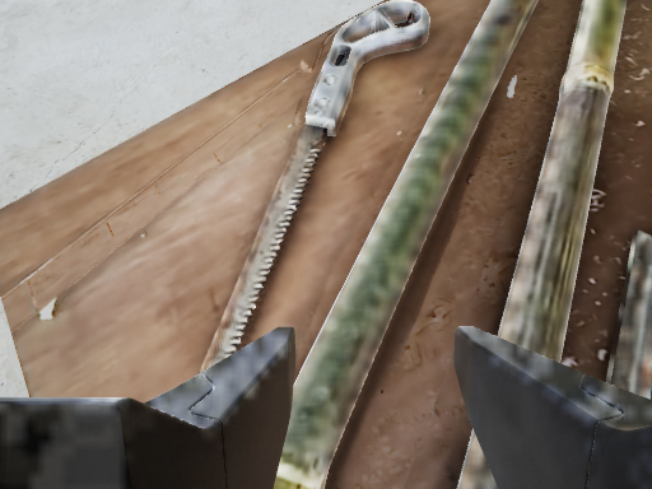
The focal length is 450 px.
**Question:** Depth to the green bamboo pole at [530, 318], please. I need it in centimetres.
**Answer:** 20.8 centimetres.

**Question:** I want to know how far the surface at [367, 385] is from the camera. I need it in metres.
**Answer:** Somewhere near 0.227 metres.

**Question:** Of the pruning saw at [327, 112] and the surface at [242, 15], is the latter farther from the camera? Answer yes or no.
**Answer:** Yes

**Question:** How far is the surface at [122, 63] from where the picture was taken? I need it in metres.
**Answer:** 1.771 metres.

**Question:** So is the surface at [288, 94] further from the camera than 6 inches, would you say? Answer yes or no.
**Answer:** Yes

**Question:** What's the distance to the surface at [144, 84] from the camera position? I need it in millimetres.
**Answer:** Its depth is about 1679 millimetres.

